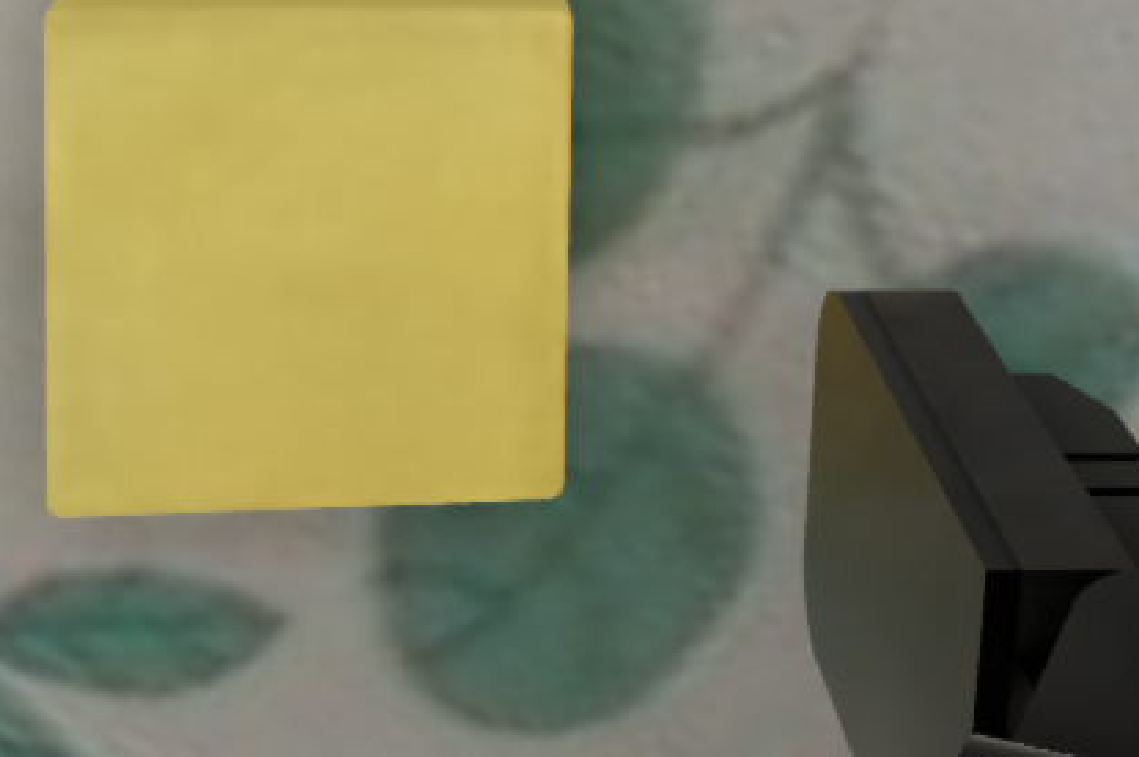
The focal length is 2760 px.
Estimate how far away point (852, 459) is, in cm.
14.6
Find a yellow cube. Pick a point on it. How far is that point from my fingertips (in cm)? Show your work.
Where the fingertips would meet: at (291, 461), depth ≈ 15.5 cm
Yellow cube: at (270, 231), depth ≈ 17.9 cm
Ahead = object depth − fingertip depth = 17.9 − 15.5 = 2.4 cm
Right of the fingertips ≈ -0.2 cm
Down from the fingertips ≈ -1.2 cm
Straight-line distance = √(ahead² + right² + down²) = √(2.4² + (-0.2)² + (-1.2)²) = 2.7 cm
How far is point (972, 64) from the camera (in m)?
0.214
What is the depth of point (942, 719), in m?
0.127
